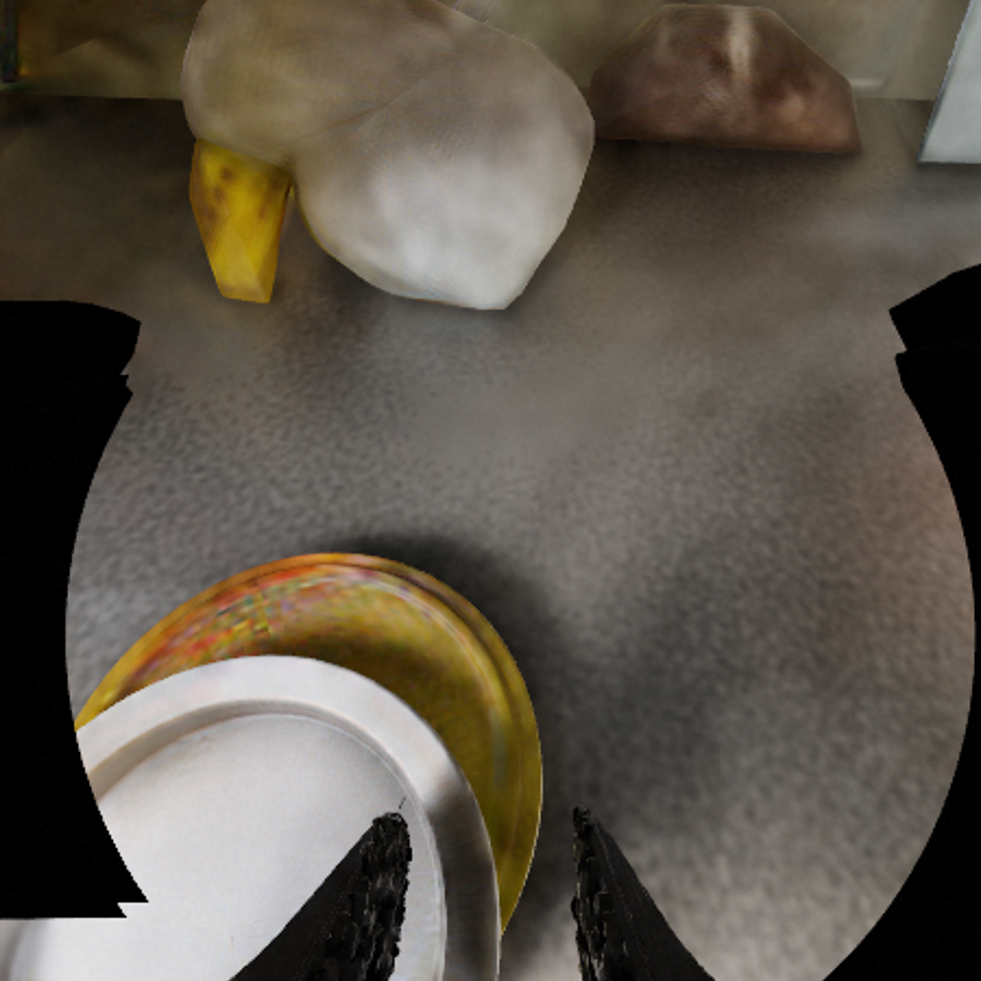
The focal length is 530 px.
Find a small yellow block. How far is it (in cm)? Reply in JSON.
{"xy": [232, 240], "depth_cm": 22.4}
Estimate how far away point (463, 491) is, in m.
0.185
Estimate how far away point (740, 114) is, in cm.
27.9
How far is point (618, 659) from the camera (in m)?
0.157
